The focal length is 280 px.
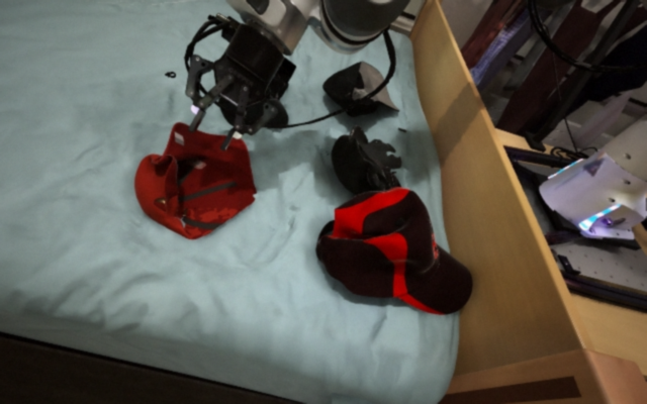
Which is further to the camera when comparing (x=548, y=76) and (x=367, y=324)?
(x=548, y=76)

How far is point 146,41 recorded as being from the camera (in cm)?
74.1

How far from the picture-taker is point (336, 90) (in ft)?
2.50

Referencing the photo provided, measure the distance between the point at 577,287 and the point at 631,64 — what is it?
4.794 ft

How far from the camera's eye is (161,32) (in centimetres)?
78.2

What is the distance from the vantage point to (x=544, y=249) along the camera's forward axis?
0.38 meters

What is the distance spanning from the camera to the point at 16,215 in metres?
0.38

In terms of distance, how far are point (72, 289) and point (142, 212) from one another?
0.432 ft

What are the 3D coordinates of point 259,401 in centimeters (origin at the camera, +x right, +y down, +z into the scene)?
(-22.6, 70.4, 97.2)

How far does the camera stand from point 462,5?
5.136 feet

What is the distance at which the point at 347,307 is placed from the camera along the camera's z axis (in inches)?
16.95

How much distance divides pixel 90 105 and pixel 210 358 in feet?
1.78

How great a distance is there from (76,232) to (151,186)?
0.360ft

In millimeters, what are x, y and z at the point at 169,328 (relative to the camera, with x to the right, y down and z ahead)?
(-216, 178, 386)

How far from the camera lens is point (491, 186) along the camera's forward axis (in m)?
0.51

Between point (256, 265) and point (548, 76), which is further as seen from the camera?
point (548, 76)

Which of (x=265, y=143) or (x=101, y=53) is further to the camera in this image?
(x=101, y=53)
